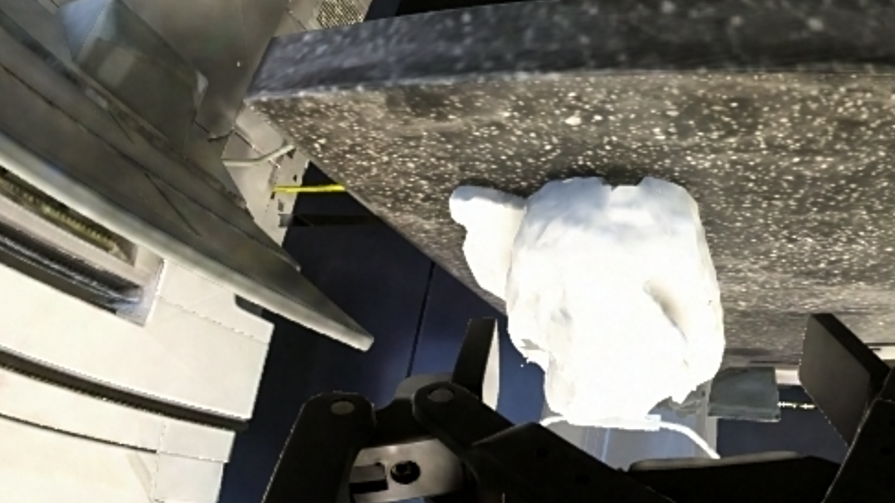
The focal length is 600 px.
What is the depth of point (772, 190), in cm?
22.0
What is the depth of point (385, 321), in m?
0.876
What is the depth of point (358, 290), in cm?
91.6
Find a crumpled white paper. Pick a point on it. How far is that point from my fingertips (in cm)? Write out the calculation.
Where the fingertips would meet: at (649, 330), depth ≈ 16.7 cm
Crumpled white paper: at (650, 327), depth ≈ 20.5 cm
Ahead = object depth − fingertip depth = 20.5 − 16.7 = 3.8 cm
Right of the fingertips ≈ 0.8 cm
Down from the fingertips ≈ 0.8 cm
Straight-line distance = √(ahead² + right² + down²) = √(3.8² + 0.8² + 0.8²) = 4.0 cm
